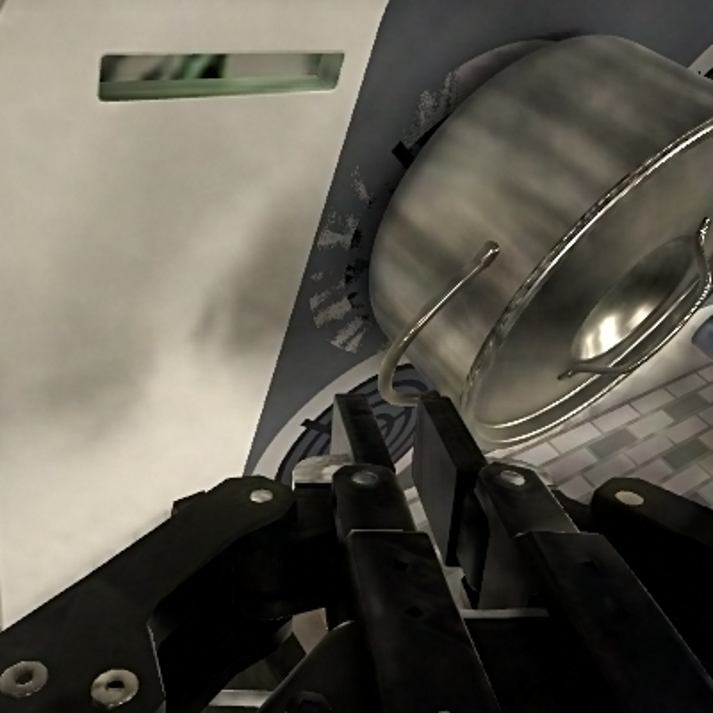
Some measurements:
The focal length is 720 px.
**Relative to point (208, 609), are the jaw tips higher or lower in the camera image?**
Higher

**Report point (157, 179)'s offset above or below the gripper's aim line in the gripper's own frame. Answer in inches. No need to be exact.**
2 inches up

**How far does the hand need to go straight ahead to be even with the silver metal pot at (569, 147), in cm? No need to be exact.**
2 centimetres

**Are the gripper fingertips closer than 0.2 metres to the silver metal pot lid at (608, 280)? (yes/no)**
Yes

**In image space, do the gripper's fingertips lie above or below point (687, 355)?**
Below

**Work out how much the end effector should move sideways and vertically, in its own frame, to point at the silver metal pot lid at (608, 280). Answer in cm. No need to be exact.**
6 centimetres right, then 3 centimetres up

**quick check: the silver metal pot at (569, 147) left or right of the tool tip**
Right

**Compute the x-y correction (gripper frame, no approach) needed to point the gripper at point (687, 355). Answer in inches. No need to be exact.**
11 inches right, then 4 inches down

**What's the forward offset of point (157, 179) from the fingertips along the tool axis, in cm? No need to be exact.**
1 centimetre

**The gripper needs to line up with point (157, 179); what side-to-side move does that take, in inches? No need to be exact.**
2 inches left

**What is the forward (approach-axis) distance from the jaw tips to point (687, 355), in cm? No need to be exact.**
33 centimetres

